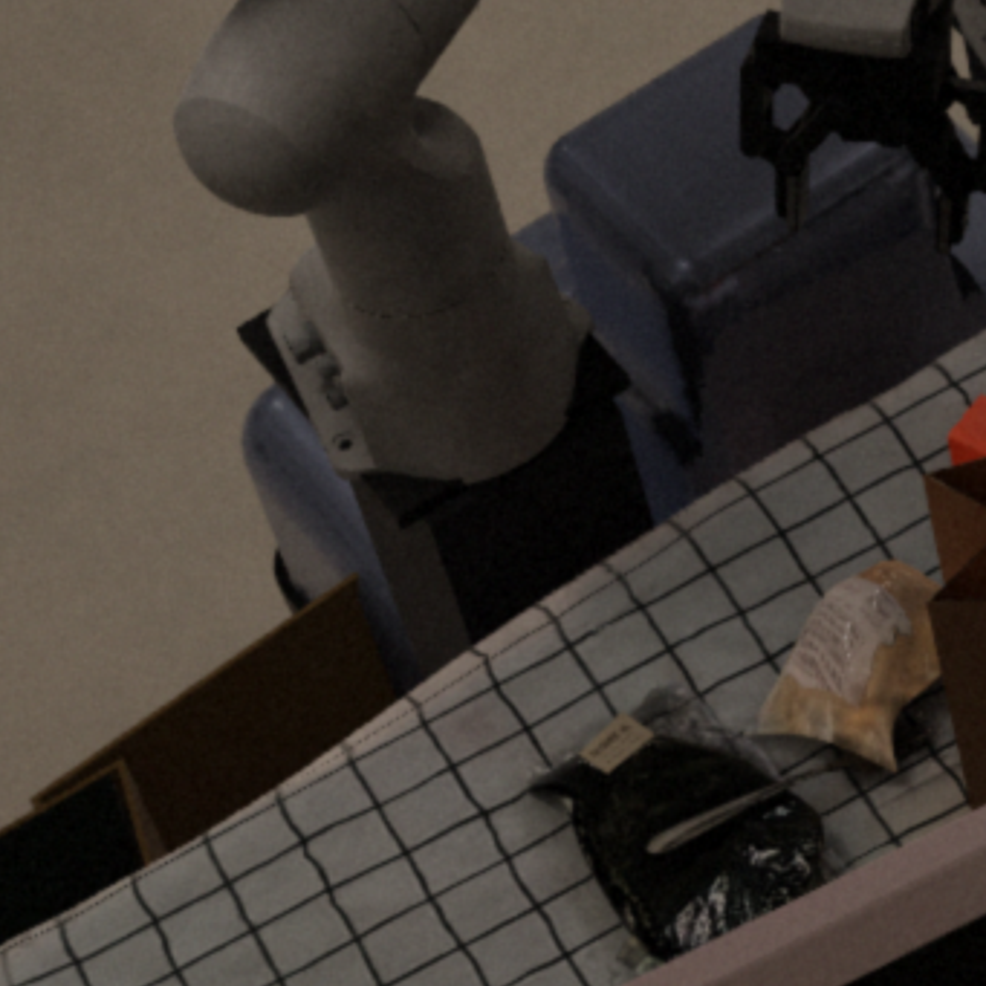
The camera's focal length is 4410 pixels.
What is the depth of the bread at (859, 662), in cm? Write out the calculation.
True span ≈ 11.5 cm
Edges: (825, 740), (904, 564)
Apparent span = √((904 − 825)² + (740 − 564)²) = 193 px
Distance from the camera = focal length × true span ÷ apparent span = 4410 × 11.5 ÷ 193 = 262.8 cm
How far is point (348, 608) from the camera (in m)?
3.144
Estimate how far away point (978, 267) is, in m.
3.209
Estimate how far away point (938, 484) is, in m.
2.293
